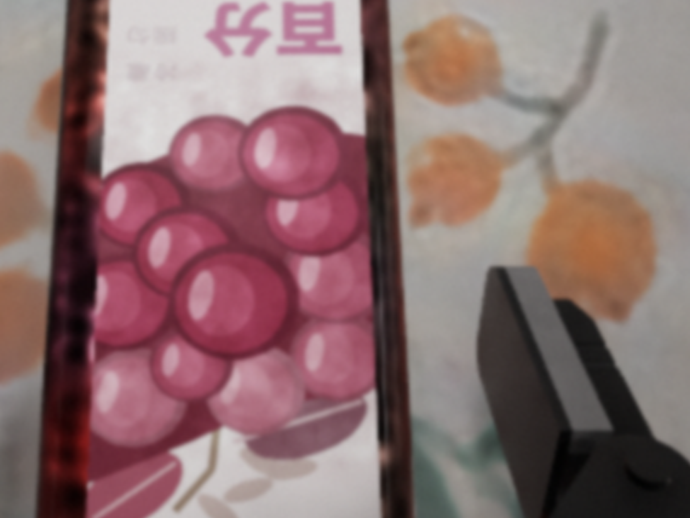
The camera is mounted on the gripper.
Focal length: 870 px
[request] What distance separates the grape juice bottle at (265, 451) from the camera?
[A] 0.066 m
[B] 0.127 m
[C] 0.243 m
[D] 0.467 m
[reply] [B] 0.127 m
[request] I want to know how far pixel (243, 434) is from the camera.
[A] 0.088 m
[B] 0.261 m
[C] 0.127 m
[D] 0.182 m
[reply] [C] 0.127 m
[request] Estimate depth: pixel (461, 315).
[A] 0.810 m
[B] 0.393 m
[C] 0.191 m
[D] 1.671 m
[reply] [C] 0.191 m
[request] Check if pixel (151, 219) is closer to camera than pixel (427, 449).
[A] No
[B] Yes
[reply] [B] Yes
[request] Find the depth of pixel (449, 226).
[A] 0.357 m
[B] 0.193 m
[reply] [B] 0.193 m
